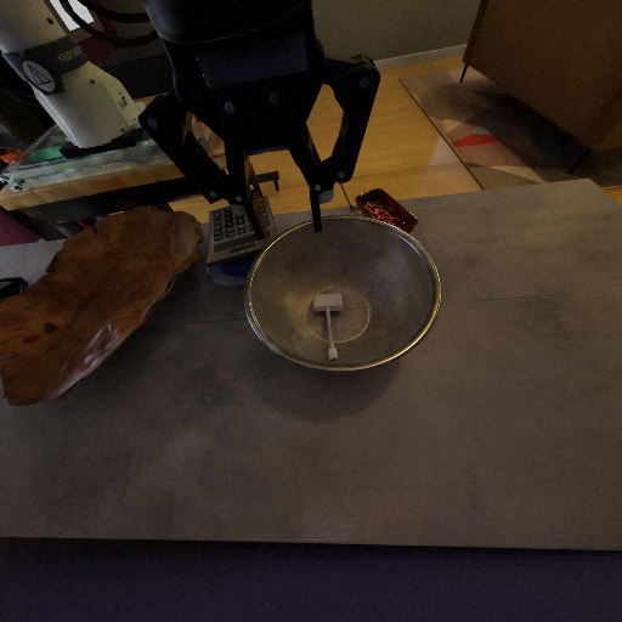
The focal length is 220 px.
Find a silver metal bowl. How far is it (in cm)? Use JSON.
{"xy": [383, 333], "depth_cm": 25.8}
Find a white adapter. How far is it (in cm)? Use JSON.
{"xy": [323, 301], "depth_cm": 28.6}
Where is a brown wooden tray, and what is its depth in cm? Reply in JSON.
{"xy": [134, 272], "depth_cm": 36.6}
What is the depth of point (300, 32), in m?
0.103
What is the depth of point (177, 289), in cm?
34.9
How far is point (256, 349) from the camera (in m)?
0.282
